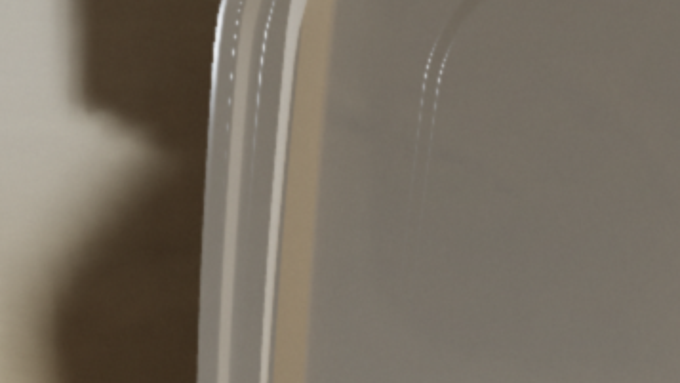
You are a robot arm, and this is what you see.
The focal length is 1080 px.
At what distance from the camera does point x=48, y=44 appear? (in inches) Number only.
7.9
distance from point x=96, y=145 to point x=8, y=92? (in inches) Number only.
0.8
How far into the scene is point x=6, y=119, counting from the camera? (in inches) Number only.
8.0
